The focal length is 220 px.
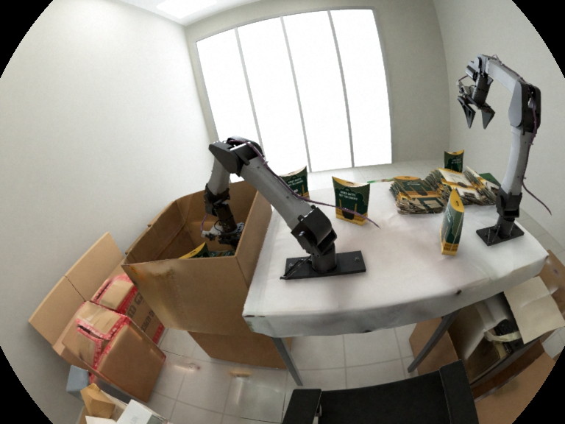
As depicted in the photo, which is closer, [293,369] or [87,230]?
[293,369]

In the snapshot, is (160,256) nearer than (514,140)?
No

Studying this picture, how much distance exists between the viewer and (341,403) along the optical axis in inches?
17.08

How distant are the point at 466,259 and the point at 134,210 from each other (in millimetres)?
2210

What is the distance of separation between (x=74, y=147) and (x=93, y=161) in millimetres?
214

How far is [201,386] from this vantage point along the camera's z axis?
857 millimetres

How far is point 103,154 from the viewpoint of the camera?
128.5 cm

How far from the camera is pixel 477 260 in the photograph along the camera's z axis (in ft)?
1.339

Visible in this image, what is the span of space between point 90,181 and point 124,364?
50.71 inches

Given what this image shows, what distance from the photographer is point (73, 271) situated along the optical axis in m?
0.904

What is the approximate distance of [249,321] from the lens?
1.539ft

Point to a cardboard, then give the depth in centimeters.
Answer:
(511, 292), 41.6 centimeters

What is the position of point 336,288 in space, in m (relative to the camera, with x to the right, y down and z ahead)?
(0.129, 0.183, 0.479)

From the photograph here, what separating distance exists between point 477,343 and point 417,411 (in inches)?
13.02

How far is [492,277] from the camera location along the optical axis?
346 mm

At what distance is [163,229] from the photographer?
0.880m

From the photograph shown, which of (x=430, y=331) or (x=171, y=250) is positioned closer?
(x=430, y=331)

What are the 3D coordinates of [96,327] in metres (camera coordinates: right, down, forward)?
(-0.968, 0.597, 0.702)
